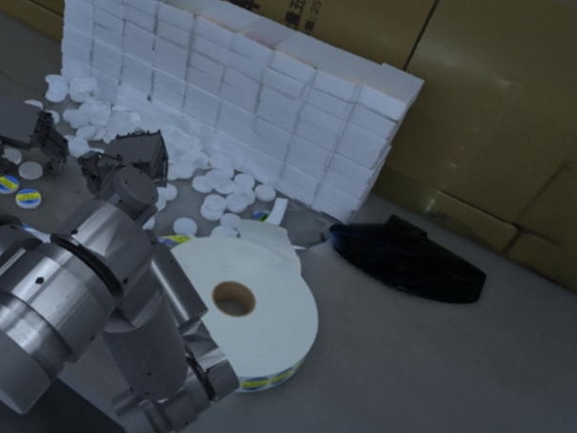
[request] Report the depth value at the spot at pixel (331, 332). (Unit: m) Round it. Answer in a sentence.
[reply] The photo places the spot at pixel (331, 332) at a depth of 1.1 m.
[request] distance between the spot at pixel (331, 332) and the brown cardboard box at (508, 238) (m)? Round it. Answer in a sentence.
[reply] Between the spot at pixel (331, 332) and the brown cardboard box at (508, 238), the distance is 0.5 m.
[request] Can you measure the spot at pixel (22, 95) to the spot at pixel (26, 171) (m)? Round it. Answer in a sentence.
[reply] The segment joining the spot at pixel (22, 95) and the spot at pixel (26, 171) has a length of 0.3 m.
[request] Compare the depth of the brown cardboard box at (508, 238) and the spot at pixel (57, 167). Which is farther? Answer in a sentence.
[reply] Out of the brown cardboard box at (508, 238) and the spot at pixel (57, 167), the one further from the camera is the brown cardboard box at (508, 238).
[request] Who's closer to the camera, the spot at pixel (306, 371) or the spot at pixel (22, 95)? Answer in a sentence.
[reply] Between the spot at pixel (306, 371) and the spot at pixel (22, 95), the one closer to the camera is the spot at pixel (306, 371).
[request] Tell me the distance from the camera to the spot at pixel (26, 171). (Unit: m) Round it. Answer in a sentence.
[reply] From the lens, the spot at pixel (26, 171) is about 1.2 m away.
